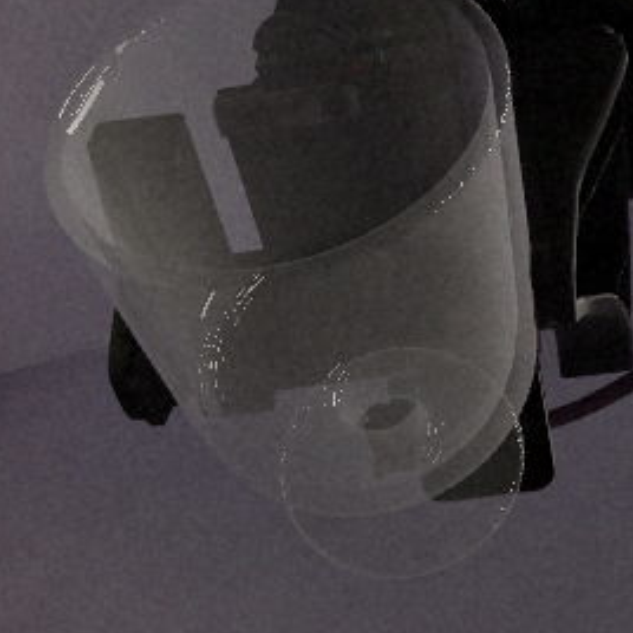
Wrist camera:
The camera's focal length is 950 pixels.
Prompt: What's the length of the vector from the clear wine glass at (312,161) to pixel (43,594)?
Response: Approx. 53.3 cm

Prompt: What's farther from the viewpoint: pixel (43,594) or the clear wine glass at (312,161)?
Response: Pixel (43,594)

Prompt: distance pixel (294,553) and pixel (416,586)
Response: Approx. 8.6 cm

